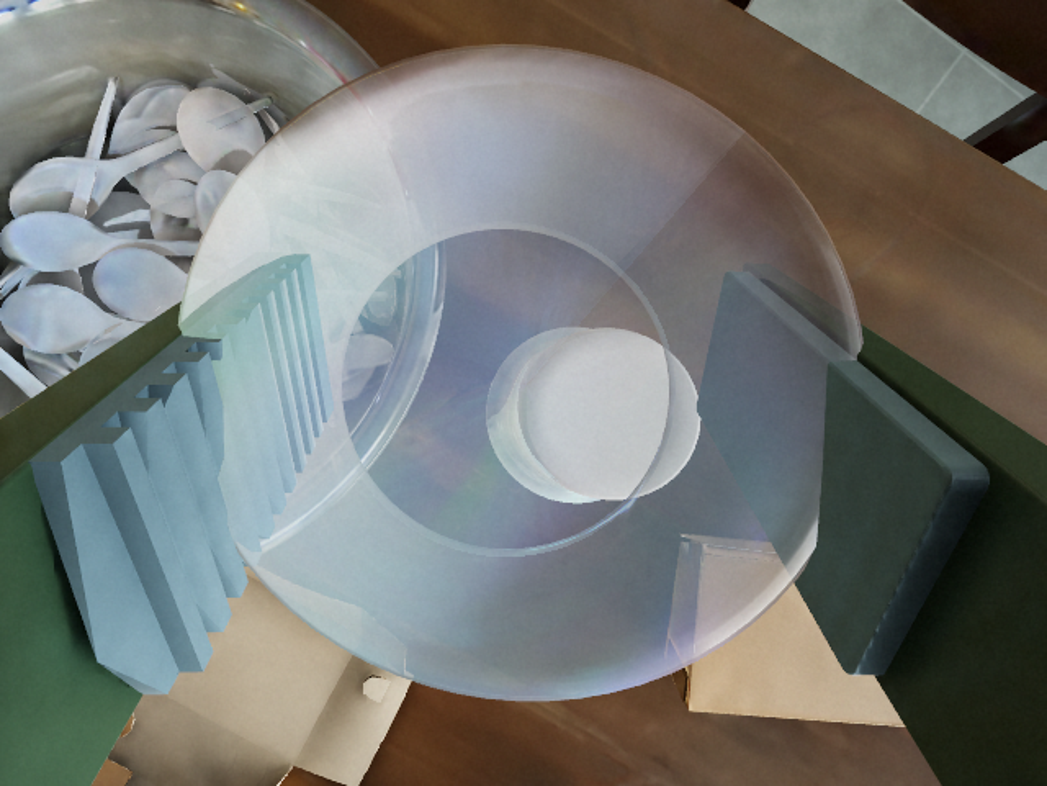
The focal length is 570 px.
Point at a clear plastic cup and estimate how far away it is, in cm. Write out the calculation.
Location: (625, 357)
Edges: (183, 293), (824, 443)
Apparent span = sqrt((824 - 183)^2 + (443 - 293)^2) = 658 px
Real span ≈ 6.1 cm
Distance from the camera = focal length * real span / apparent span = 570 * 6.1 / 658 = 5.3 cm
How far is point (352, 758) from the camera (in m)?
0.367
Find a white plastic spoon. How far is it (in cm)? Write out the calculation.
Location: (51, 329)
Edges: (55, 353), (82, 295)
Apparent span = sqrt((82 - 55)^2 + (353 - 295)^2) = 64 px
Real span ≈ 3.7 cm
Distance from the camera = focal length * real span / apparent span = 570 * 3.7 / 64 = 33.0 cm
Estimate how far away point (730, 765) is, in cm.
38.1
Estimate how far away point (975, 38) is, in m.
0.430
